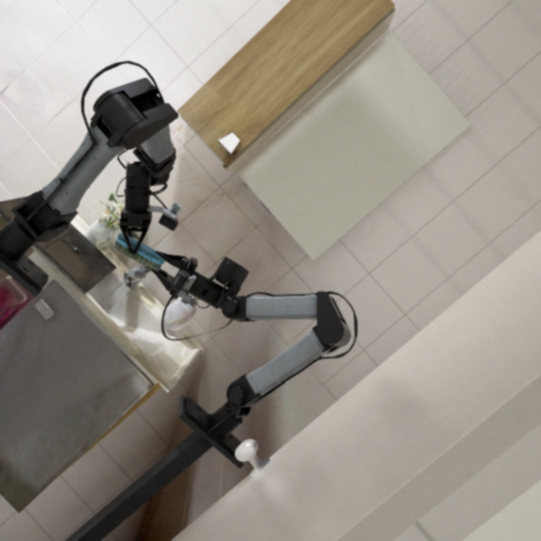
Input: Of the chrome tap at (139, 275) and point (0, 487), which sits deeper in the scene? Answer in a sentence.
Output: Of the pair the chrome tap at (139, 275) and point (0, 487), the one farther out is the chrome tap at (139, 275).
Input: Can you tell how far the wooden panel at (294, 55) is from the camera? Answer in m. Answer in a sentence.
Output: From the lens, the wooden panel at (294, 55) is about 1.42m away.
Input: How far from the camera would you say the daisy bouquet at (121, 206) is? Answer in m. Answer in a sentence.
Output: Seen from the camera, the daisy bouquet at (121, 206) lies at a depth of 1.50m.
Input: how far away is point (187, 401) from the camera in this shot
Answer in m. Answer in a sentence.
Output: Point (187, 401) is at a depth of 1.26m.
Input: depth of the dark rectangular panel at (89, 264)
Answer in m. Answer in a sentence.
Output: From the viewpoint of this photo, the dark rectangular panel at (89, 264) is 1.40m away.
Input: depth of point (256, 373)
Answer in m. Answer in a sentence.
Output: Relative to the camera, point (256, 373) sits at a depth of 1.26m.
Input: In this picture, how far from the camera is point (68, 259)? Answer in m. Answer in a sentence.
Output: The camera depth at point (68, 259) is 1.33m.
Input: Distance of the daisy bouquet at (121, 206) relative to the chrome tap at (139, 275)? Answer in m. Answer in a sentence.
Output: The distance separating the chrome tap at (139, 275) and the daisy bouquet at (121, 206) is roughly 0.20m.
